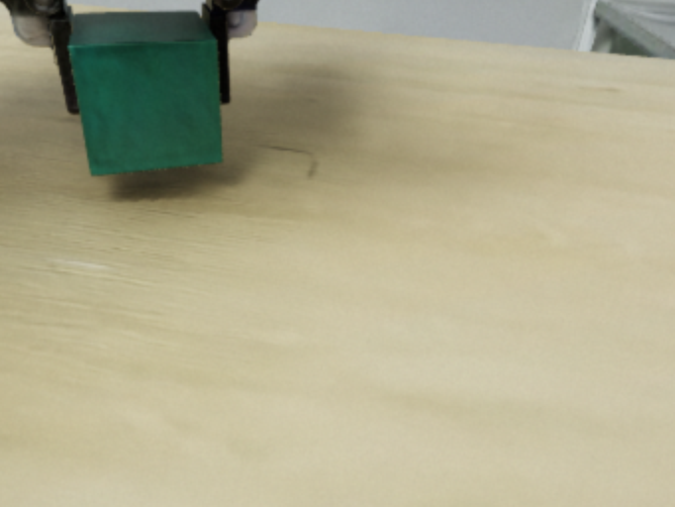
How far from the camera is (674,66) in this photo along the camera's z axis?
0.45 metres

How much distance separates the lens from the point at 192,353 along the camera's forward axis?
6.39 inches

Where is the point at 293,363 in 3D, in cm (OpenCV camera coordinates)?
(-1.3, 2.8, 16.2)

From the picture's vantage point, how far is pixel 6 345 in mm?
159

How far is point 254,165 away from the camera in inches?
10.09

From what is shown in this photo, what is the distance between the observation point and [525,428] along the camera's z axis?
15.2cm

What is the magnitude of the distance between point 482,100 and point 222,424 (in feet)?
0.91

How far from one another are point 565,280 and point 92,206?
17.8 cm

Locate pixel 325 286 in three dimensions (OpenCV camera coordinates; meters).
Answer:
(-0.005, 0.009, 0.190)

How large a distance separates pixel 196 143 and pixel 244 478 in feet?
0.41

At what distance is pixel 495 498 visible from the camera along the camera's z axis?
0.14 m

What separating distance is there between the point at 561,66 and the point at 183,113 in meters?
0.33

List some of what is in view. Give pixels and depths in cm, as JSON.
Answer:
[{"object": "green block", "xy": [117, 74], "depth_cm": 18.7}]

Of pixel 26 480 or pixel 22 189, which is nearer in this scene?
pixel 26 480

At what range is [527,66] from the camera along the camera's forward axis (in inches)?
16.54

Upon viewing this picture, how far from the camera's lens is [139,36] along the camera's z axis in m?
0.19
